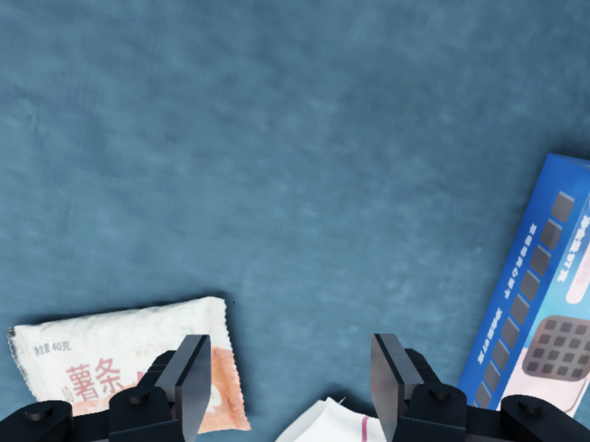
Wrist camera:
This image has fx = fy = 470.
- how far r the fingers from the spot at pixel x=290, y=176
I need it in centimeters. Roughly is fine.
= 15
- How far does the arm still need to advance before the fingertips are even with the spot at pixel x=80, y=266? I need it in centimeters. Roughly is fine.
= 15
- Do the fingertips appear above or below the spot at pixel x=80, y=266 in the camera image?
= below
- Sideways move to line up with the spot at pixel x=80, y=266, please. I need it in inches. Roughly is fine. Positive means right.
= -5
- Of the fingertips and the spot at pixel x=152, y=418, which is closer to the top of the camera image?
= the fingertips
